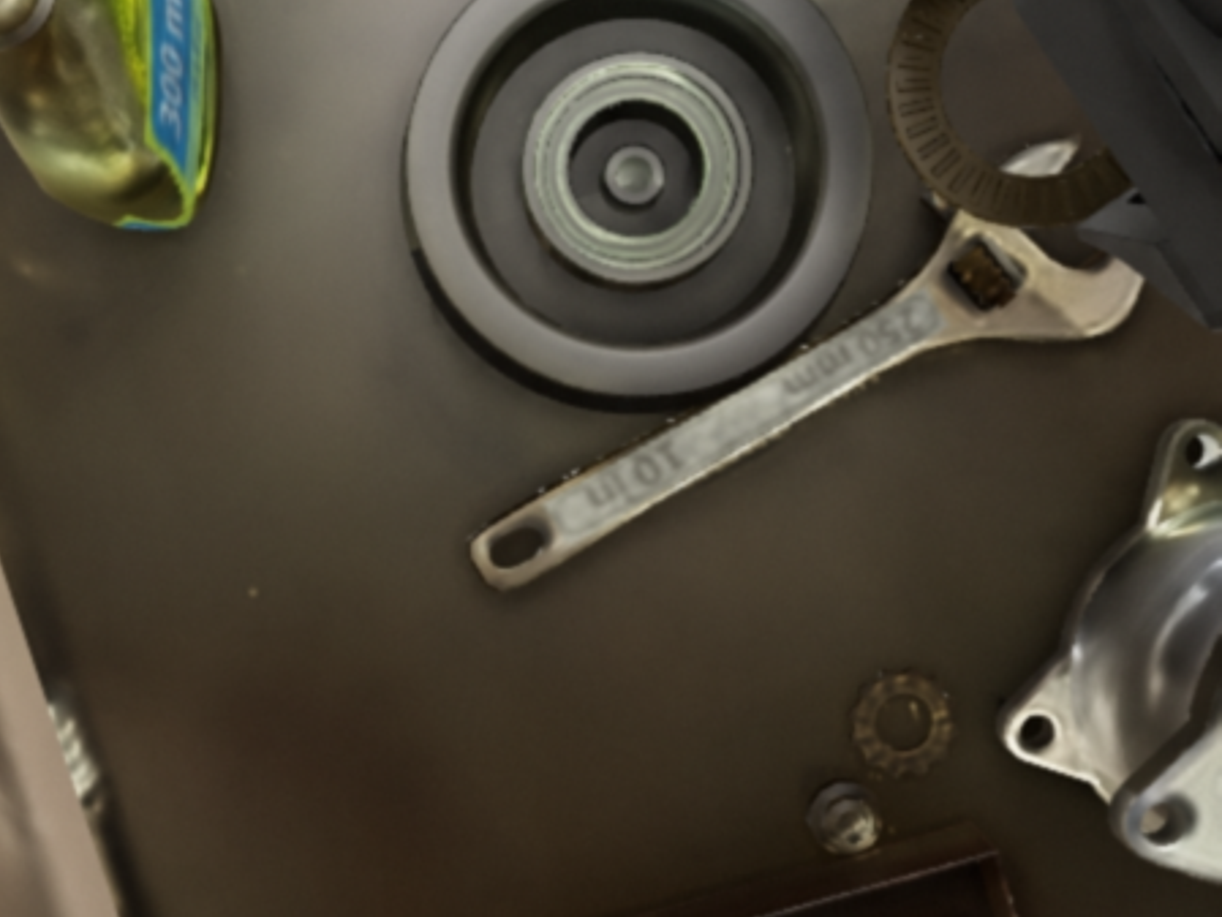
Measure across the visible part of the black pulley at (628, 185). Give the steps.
Physical size ≈ 13.4 cm
Edges: (400, 185), (872, 185)
Apparent size = 872 - 400 = 472 px
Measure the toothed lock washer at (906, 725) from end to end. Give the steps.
Physical size ≈ 3.3 cm
Edges: (874, 680), (932, 761)
Apparent size = √((932 - 874)² + (761 - 680)²) = 100 px
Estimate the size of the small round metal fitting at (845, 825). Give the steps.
Physical size ≈ 2.5 cm
Edges: (845, 778), (845, 853)
Apparent size = 853 - 778 = 75 px
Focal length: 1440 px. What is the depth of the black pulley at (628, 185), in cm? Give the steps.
Depth = focal length × physical size / apparent size = 1440 × 13.4 / 472 = 40.9 cm
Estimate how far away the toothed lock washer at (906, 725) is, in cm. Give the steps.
Depth = focal length × physical size / apparent size = 1440 × 3.3 / 100 = 47.5 cm
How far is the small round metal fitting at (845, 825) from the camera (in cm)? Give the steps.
Depth = focal length × physical size / apparent size = 1440 × 2.5 / 75 = 48.0 cm
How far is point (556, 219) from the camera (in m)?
0.419
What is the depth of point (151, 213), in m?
0.428
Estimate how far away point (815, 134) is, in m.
0.412
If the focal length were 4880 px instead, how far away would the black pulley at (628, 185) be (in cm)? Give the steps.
Depth = focal length × physical size / apparent size = 4880 × 13.4 / 472 = 138.5 cm
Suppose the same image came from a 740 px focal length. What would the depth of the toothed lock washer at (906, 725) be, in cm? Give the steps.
Depth = focal length × physical size / apparent size = 740 × 3.3 / 100 = 24.4 cm
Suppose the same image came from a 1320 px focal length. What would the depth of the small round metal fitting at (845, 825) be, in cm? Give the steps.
Depth = focal length × physical size / apparent size = 1320 × 2.5 / 75 = 44.0 cm
